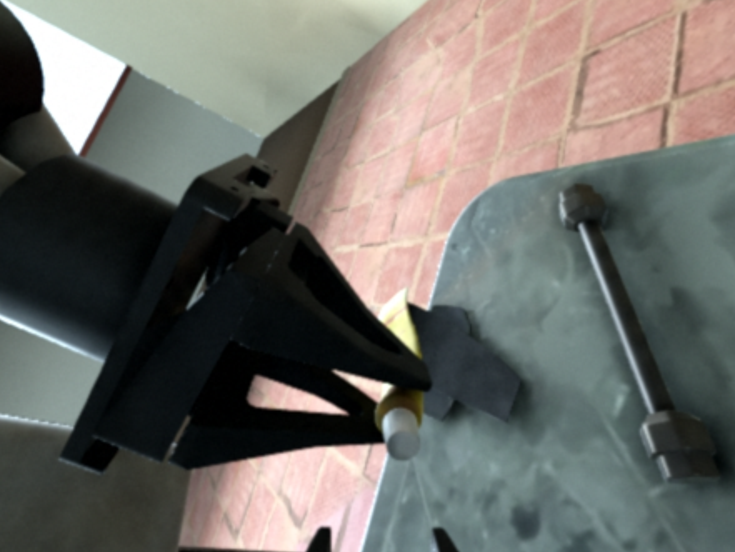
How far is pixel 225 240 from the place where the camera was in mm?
162

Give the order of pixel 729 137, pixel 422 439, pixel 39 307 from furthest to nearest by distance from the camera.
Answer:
pixel 422 439 > pixel 729 137 > pixel 39 307

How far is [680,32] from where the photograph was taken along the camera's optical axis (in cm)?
97.3

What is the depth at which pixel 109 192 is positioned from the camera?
0.13m

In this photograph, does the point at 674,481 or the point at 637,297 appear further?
the point at 637,297

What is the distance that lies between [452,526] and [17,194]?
0.774 ft

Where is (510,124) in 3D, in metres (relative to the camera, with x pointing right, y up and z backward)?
(0.496, 0.536, -1.405)

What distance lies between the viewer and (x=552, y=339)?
0.21 m

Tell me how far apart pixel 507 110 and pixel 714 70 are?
2.089 ft

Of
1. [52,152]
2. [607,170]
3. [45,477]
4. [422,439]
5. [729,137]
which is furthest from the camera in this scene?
[45,477]

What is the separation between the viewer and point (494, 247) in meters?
0.26

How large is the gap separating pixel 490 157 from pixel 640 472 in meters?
1.41

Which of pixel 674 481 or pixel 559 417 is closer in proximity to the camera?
pixel 674 481

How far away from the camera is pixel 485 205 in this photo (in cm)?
28.0

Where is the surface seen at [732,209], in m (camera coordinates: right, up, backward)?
(0.143, 0.028, -0.163)

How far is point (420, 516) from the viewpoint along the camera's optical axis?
252 mm

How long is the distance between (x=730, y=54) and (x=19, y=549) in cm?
132.4

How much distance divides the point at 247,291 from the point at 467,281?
18.5 cm

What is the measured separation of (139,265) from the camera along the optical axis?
0.404 feet

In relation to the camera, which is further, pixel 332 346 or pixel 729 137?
pixel 729 137

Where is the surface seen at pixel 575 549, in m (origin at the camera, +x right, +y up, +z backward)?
(0.084, -0.106, -0.183)

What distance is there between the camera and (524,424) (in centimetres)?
21.5
